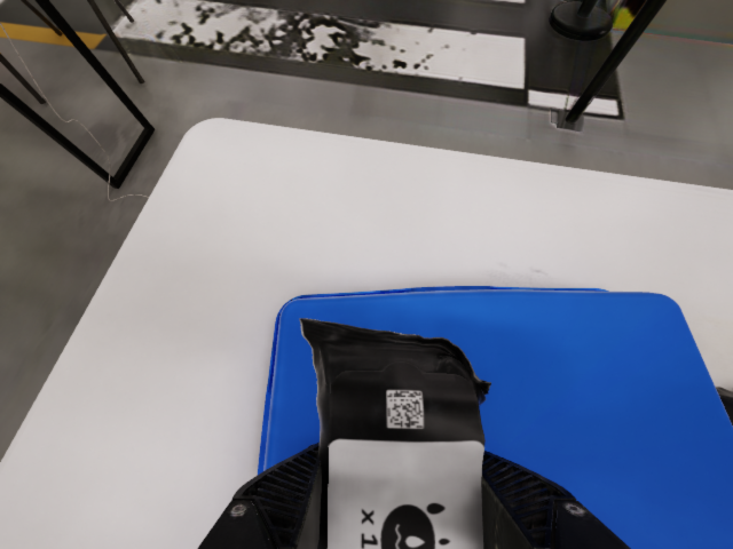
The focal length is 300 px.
The distance between the lens and the black packet at pixel (422, 490) is 10 centimeters.
Going straight from the spot at pixel (306, 70) to the black packet at pixel (422, 490) covers 184 centimeters.
Comparing the spot at pixel (564, 297) and the spot at pixel (62, 336), the smaller distance from the camera belongs to the spot at pixel (564, 297).
